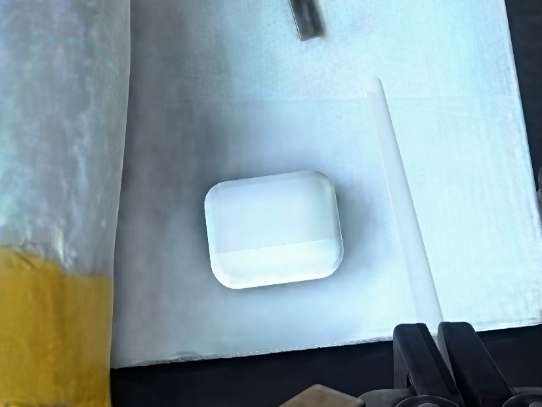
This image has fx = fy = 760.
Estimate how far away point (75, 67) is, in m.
0.275
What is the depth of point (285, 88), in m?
0.332
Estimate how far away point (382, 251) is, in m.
0.317
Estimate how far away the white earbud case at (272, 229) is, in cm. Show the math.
Real size ≈ 5.2 cm
Opposite edges: (208, 238), (339, 221)
Size in the image = √((339 − 208)² + (238 − 221)²) = 132 px
Distance = focal length × real size ÷ size in the image = 760 × 5.2 ÷ 132 = 29.9 cm
